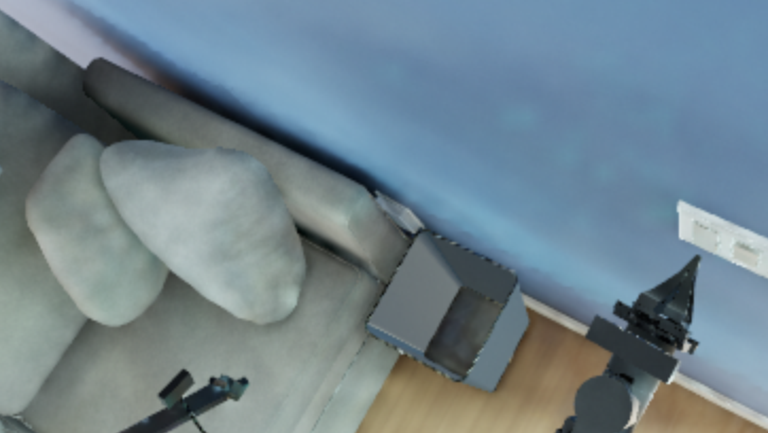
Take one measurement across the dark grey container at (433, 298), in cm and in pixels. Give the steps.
True size ≈ 27.3 cm
Edges: (424, 366), (483, 255)
Apparent size = √((483 − 424)² + (366 − 255)²) = 126 px
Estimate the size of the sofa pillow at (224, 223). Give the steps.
True size ≈ 43.9 cm
Edges: (133, 140), (298, 292)
Apparent size = √((298 − 133)² + (292 − 140)²) = 224 px
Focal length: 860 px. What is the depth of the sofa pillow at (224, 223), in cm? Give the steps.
Distance from the camera = focal length × true size / apparent size = 860 × 43.9 / 224 = 168.5 cm
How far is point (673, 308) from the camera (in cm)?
87.2
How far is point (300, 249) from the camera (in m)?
1.76
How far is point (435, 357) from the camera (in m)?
2.15
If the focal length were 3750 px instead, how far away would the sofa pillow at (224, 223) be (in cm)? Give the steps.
Distance from the camera = focal length × true size / apparent size = 3750 × 43.9 / 224 = 734.9 cm
